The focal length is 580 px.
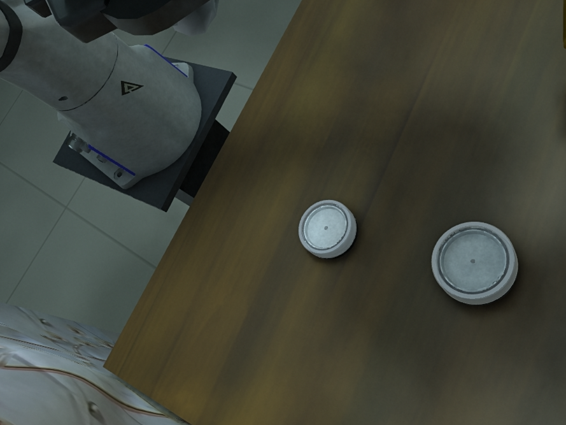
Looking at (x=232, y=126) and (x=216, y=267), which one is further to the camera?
(x=232, y=126)

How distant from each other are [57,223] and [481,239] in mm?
1686

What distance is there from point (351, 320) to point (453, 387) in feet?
0.37

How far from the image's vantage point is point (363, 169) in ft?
2.04

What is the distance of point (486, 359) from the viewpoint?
0.50m

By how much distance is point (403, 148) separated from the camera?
607 mm

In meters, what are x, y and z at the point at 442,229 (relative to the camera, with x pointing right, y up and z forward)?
(0.153, -0.016, 0.557)

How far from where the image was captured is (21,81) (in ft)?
1.94

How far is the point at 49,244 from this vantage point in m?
1.91

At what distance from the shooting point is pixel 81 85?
2.019ft

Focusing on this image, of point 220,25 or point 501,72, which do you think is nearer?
point 501,72

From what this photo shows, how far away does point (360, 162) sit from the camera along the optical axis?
0.62m

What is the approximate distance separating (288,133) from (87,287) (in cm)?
127.6

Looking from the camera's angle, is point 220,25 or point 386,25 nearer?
point 386,25

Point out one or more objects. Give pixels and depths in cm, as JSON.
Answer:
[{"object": "white round jar", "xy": [482, 278], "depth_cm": 50.3}]

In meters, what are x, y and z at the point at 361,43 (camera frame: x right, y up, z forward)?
(0.092, 0.199, 0.682)

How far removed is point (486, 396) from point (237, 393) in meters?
0.24

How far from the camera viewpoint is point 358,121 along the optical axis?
0.64 metres
